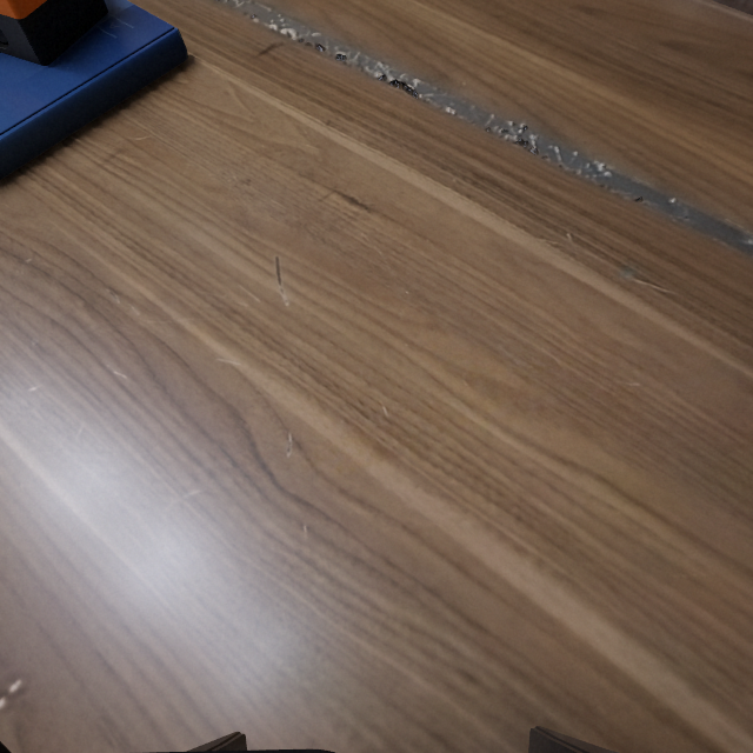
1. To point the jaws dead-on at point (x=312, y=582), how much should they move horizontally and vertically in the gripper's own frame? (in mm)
left by 32 mm, down by 31 mm
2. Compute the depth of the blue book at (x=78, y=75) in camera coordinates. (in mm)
around 382 mm
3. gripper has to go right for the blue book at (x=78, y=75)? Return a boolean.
false
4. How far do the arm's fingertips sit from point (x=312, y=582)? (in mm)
around 115 mm
